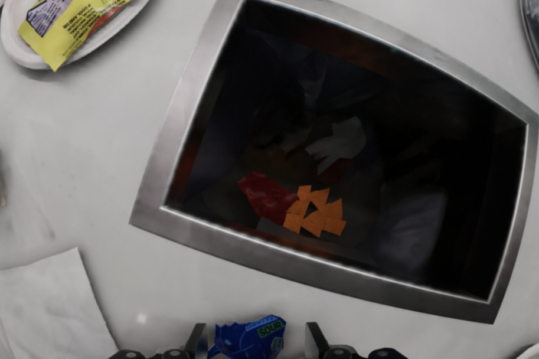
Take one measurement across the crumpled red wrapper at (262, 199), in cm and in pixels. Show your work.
Physical size: about 6.1 cm
Edge pixels: (255, 211), (274, 181)
Apparent size = sqrt((274 - 255)^2 + (211 - 181)^2) = 36 px
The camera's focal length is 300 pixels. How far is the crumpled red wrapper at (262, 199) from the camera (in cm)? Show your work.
Distance from the camera = focal length * physical size / apparent size = 300 * 6.1 / 36 = 50.8 cm
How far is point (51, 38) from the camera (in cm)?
16.5
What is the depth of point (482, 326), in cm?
17.7
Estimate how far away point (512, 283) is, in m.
0.179
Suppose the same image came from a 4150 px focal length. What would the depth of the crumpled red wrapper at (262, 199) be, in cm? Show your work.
Distance from the camera = focal length * physical size / apparent size = 4150 * 6.1 / 36 = 703.2 cm
